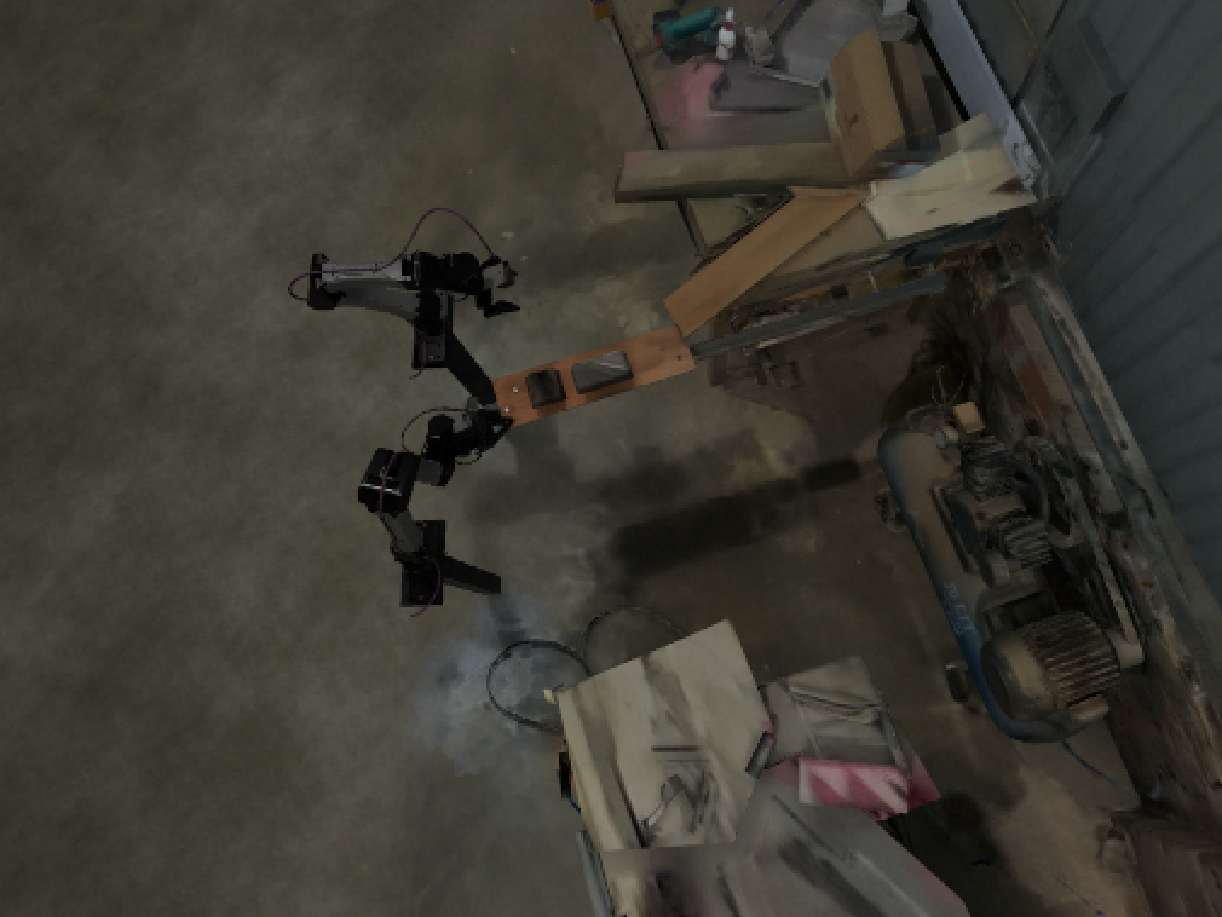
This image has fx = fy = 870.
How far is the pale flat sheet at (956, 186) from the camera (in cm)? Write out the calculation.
True size: about 41.4 cm
Edge pixels: (878, 233), (1008, 157)
Apparent size = sqrt((1008 - 878)^2 + (233 - 157)^2) = 151 px
Depth = focal length * true size / apparent size = 870 * 41.4 / 151 = 238.5 cm
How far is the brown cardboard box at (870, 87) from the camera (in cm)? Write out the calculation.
True size: about 37.4 cm
Edge pixels: (856, 35), (895, 178)
Apparent size = sqrt((895 - 856)^2 + (178 - 35)^2) = 148 px
Depth = focal length * true size / apparent size = 870 * 37.4 / 148 = 219.9 cm
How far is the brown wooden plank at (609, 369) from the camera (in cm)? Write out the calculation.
True size: about 50.0 cm
Edge pixels: (498, 405), (686, 345)
Apparent size = sqrt((686 - 498)^2 + (405 - 345)^2) = 197 px
Depth = focal length * true size / apparent size = 870 * 50.0 / 197 = 220.8 cm
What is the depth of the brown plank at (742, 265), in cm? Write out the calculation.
True size: about 55.8 cm
Edge pixels: (673, 320), (836, 193)
Apparent size = sqrt((836 - 673)^2 + (320 - 193)^2) = 207 px
Depth = focal length * true size / apparent size = 870 * 55.8 / 207 = 234.5 cm
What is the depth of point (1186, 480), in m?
2.109
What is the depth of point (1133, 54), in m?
1.839
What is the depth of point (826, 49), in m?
2.436
